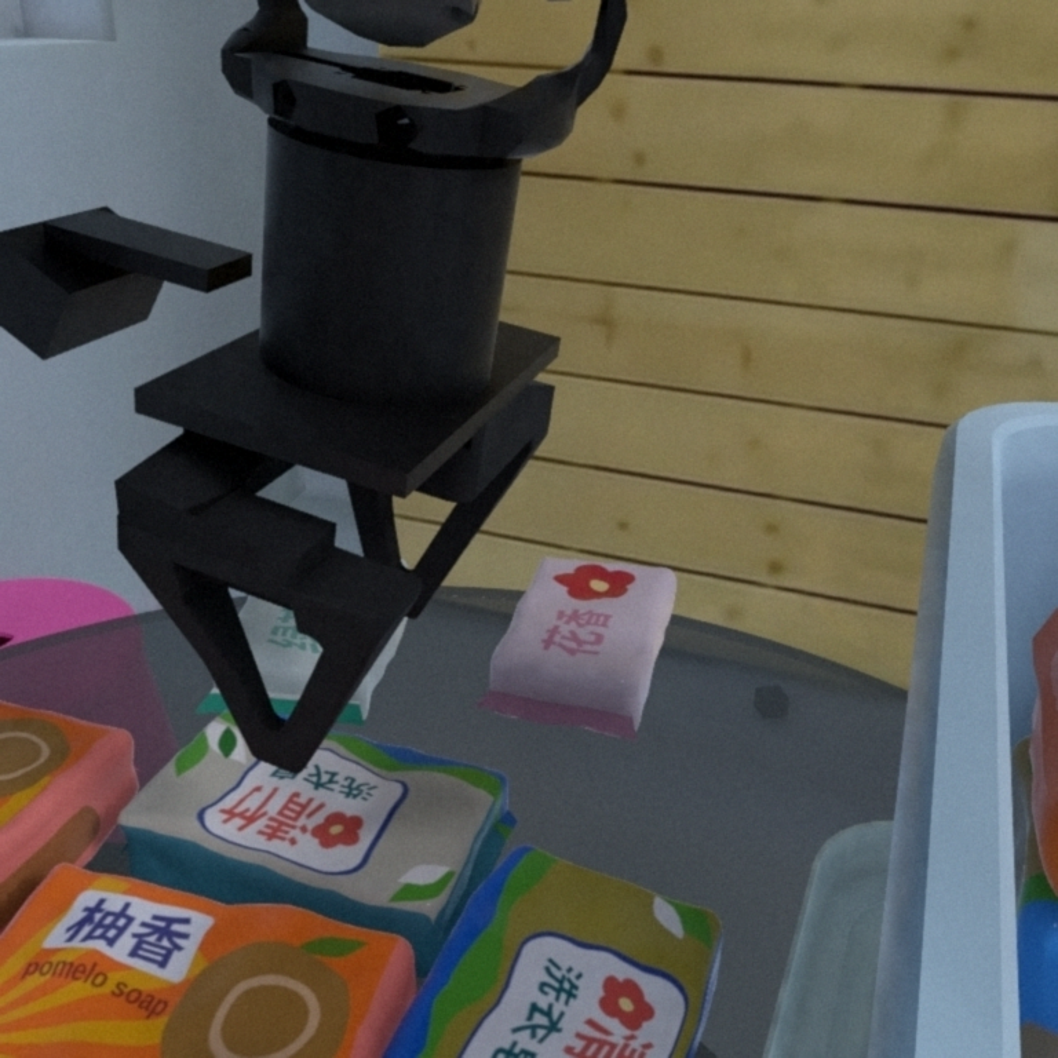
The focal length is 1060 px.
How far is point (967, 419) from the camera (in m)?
0.247
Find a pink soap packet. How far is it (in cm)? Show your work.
Location: (584, 624)
Edge pixels: (511, 621), (654, 661)
Size in the image = sqrt((654 - 511)**2 + (661 - 621)**2) = 148 px
Actual size ~ 6.1 cm
Distance from the camera = focal length * actual size / size in the image = 1060 * 6.1 / 148 = 43.7 cm
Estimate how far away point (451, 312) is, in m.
0.234
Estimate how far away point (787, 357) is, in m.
1.061
